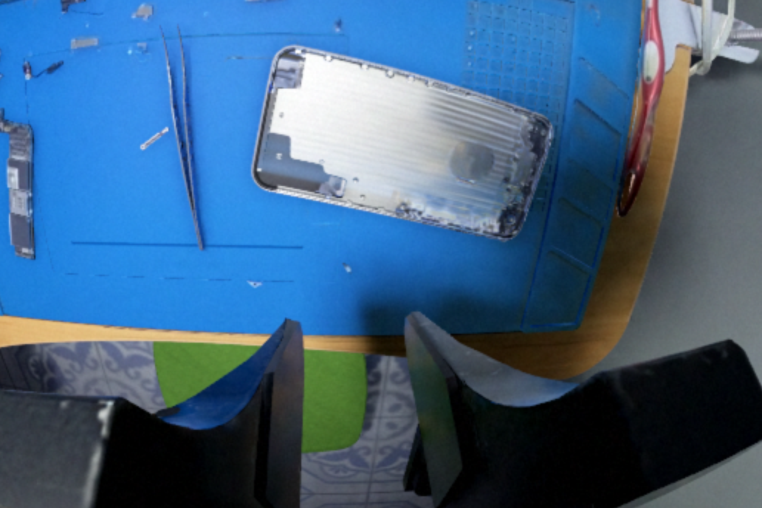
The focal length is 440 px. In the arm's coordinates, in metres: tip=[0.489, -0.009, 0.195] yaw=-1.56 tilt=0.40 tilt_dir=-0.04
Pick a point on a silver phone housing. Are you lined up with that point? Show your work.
Silver phone housing: at (446, 132)
Going straight down, the gripper lands at: (336, 207)
Offset right in the picture ~ 0.061 m
Offset up in the picture ~ 0.039 m
Picture right, in the arm's axes = (cos(yaw), sin(yaw)) = (cos(-1.56), sin(-1.56)) = (0.011, -1.000)
Picture up, in the arm's axes = (-sin(yaw), cos(yaw)) = (1.000, 0.011)
Move = offset right * picture right + offset up * picture up = 0.061 * (0.011, -1.000) + 0.039 * (1.000, 0.011) = (0.040, -0.061) m
Goal = tip + move = (0.489, -0.009) + (0.040, -0.061) = (0.529, -0.070) m
Distance to move = sqrt(0.040**2 + (-0.061)**2) = 0.073 m
Lined up (within 0.02 m)? 0.073 >= 0.02, so no
